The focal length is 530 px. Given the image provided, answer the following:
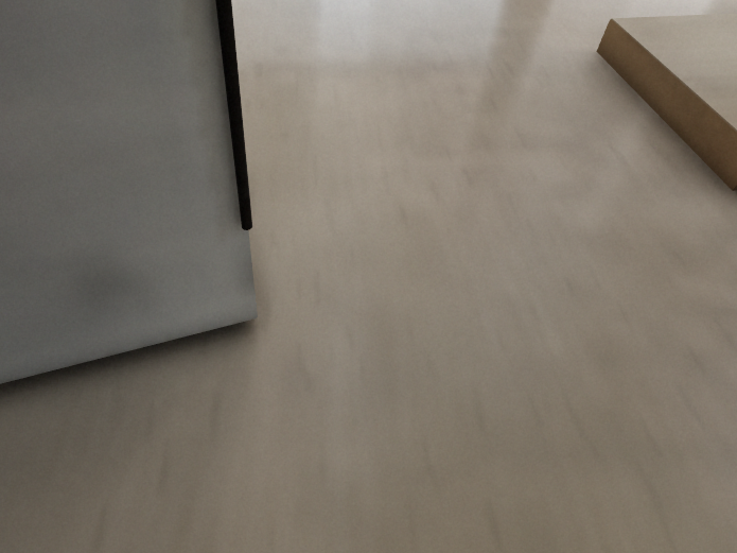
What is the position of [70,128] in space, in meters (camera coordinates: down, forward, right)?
(-0.020, 0.068, -0.041)

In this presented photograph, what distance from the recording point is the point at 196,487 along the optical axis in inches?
3.82

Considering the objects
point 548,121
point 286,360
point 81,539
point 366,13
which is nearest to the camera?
point 81,539

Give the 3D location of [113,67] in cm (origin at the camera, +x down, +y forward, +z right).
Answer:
(-2.7, 6.4, -3.3)

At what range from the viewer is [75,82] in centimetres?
6.3

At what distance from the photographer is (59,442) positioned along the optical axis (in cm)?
9.9

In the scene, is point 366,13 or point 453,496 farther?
point 366,13

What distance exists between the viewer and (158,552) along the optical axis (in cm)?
9.0

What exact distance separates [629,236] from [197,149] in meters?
0.119

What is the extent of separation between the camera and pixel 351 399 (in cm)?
11.1

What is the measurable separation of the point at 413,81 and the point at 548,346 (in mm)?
113

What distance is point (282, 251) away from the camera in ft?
0.440

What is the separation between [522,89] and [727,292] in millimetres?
94

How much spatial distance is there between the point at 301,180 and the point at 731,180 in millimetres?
125

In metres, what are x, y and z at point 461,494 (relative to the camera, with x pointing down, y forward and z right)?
(0.039, 0.102, 0.016)

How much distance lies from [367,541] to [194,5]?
8.8 centimetres

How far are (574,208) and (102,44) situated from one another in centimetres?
13.0

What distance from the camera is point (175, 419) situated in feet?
0.342

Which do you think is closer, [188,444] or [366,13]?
[188,444]

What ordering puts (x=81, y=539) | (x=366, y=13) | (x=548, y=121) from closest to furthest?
(x=81, y=539) → (x=548, y=121) → (x=366, y=13)

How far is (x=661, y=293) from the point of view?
0.136 metres

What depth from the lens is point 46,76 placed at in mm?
61
